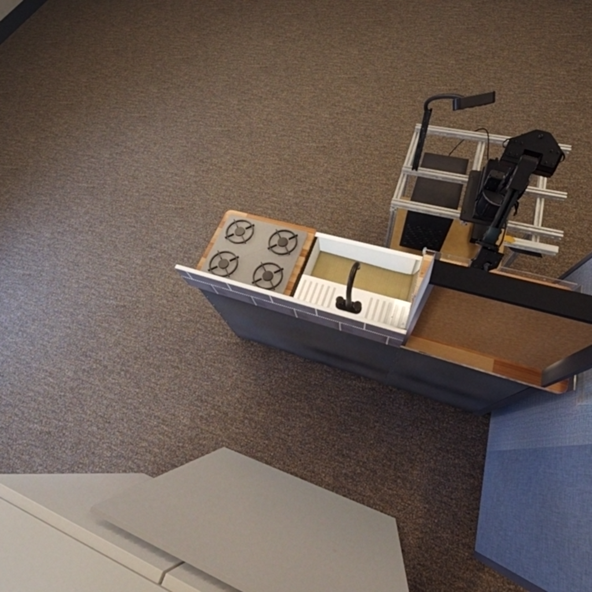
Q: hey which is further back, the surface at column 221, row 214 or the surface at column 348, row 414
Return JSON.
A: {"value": "surface at column 221, row 214"}
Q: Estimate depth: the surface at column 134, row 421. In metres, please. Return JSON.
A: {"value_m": 1.49}
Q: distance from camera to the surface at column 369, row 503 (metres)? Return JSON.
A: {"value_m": 1.27}
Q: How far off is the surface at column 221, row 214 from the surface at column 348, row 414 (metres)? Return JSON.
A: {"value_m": 1.18}
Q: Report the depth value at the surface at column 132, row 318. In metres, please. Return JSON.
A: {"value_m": 1.70}
